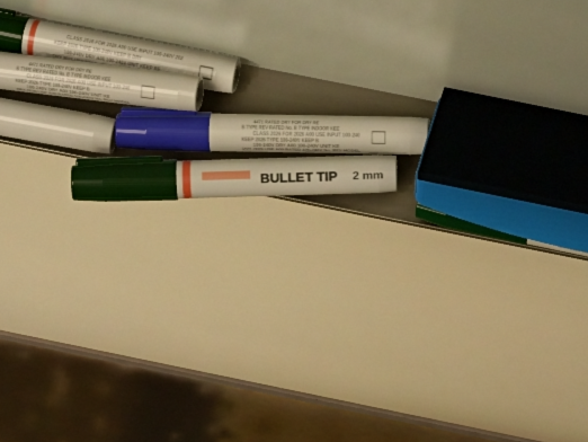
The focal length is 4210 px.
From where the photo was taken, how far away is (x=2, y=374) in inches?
105.38

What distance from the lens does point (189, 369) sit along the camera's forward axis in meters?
2.65

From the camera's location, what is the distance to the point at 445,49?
1.76 metres

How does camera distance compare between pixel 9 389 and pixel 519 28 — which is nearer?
pixel 519 28

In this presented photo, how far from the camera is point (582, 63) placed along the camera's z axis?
1.73m

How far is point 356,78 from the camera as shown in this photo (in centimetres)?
183.9

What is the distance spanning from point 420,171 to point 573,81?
0.253 ft

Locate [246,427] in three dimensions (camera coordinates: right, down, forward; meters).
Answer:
(-0.030, 0.130, 2.653)

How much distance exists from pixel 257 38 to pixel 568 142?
0.463 feet

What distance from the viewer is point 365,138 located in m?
1.83

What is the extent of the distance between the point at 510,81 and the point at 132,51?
17.5cm

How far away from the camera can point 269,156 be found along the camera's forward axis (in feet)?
6.06

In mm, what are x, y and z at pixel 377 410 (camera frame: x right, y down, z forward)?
(52, 119, 2632)

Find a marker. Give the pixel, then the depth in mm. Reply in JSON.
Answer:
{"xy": [309, 176], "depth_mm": 1824}

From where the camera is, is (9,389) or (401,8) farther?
(9,389)

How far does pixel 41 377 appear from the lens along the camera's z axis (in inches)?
105.27

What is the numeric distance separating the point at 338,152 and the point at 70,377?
2.825 feet
